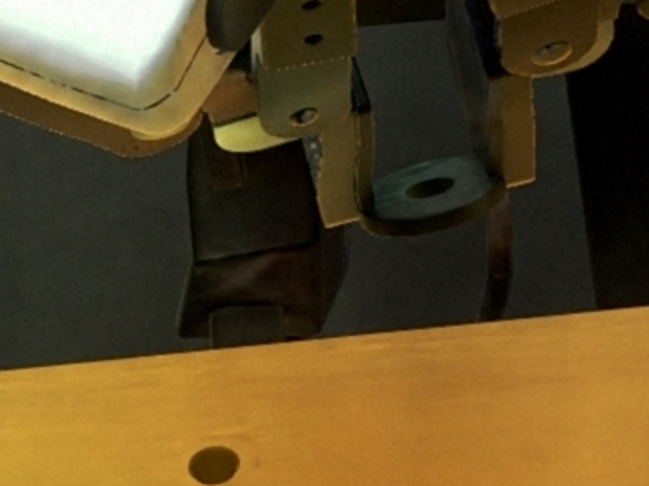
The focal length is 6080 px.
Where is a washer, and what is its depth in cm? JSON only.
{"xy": [463, 204], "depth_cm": 81.1}
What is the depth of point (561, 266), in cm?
218.4
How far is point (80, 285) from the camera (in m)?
2.210
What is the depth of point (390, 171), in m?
2.227
